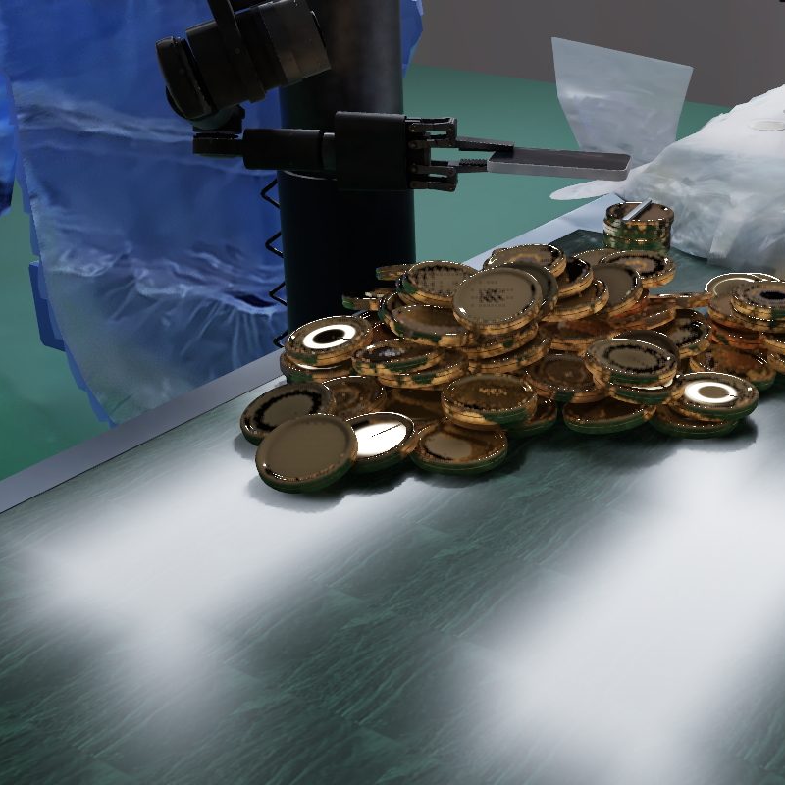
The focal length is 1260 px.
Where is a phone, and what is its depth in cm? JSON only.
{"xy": [573, 168], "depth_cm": 141.8}
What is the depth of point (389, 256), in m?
1.659
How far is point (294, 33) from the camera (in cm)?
114.9
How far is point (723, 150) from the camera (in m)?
1.485
